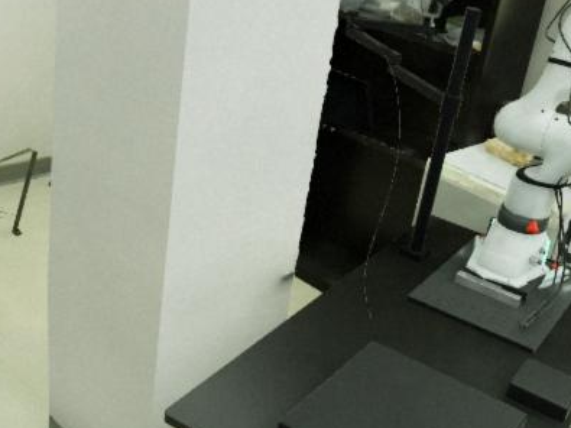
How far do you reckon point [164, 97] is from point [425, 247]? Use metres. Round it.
0.8 m.

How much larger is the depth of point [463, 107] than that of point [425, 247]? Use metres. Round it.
1.1 m.

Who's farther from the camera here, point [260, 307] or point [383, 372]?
Point [260, 307].

